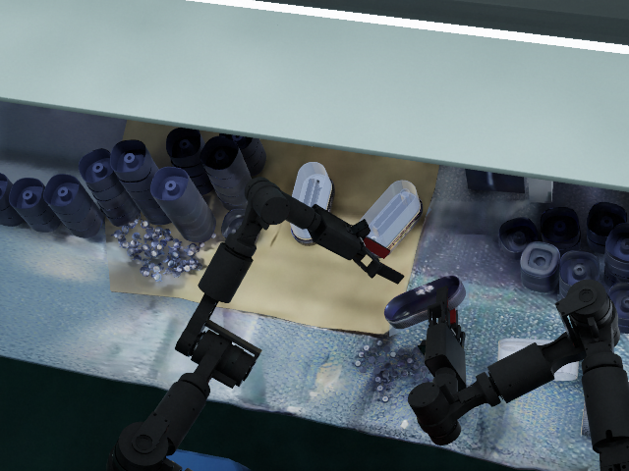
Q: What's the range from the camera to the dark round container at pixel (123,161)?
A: 8.8 ft
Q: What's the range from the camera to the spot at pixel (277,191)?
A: 7.5 ft
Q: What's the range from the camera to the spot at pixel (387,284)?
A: 8.8 ft
